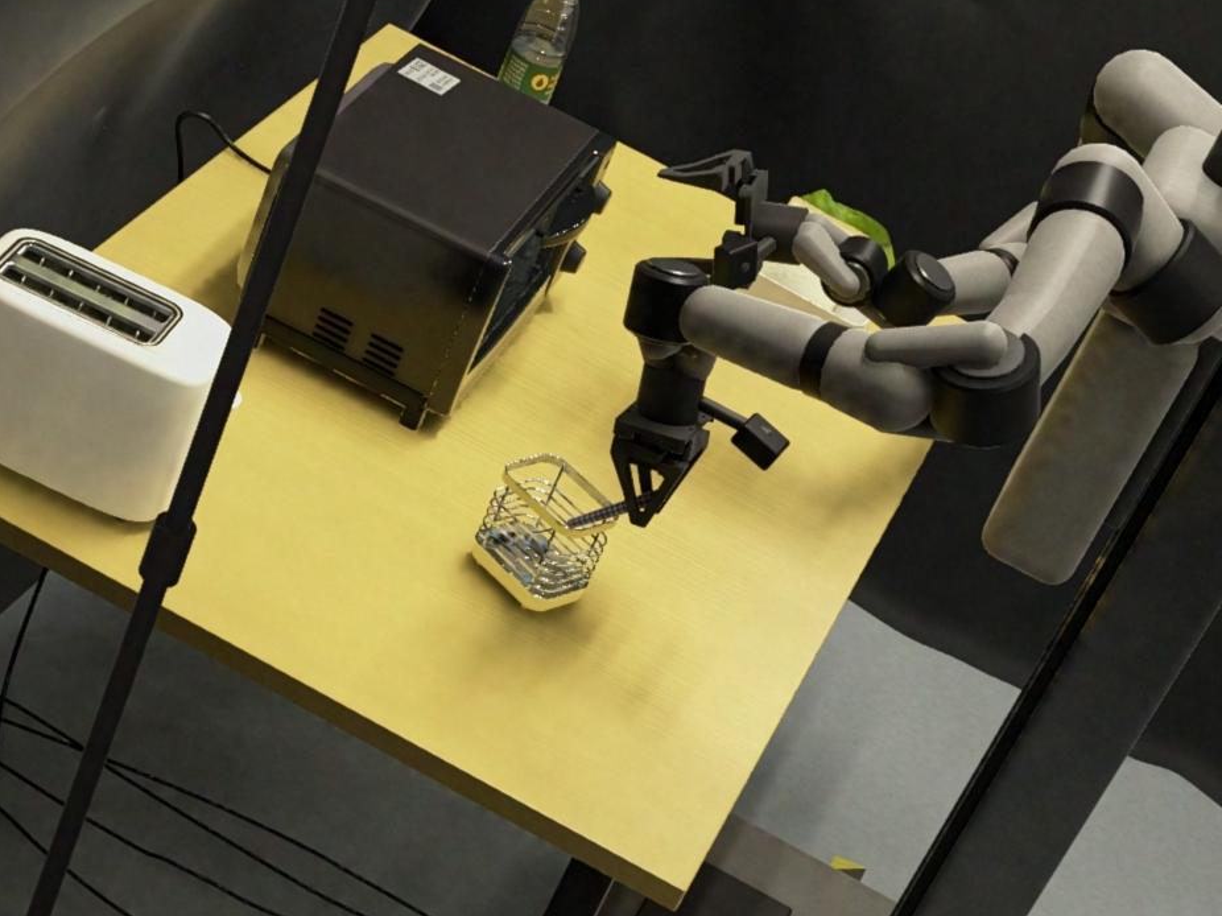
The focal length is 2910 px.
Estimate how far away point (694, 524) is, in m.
2.835
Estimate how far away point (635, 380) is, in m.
3.012
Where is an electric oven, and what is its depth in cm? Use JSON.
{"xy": [438, 261], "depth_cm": 270.0}
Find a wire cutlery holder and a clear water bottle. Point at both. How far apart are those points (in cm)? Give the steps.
Wire cutlery holder: pixel (519, 572), depth: about 260.7 cm
Clear water bottle: pixel (541, 40), depth: about 323.4 cm
Offset across the image: about 58.4 cm
Depth offset = 323.4 - 260.7 = 62.7 cm
Straight-line distance = sqrt(offset across the image^2 + depth offset^2) = sqrt(58.4^2 + 62.7^2) = 85.7 cm
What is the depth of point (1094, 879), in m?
3.834
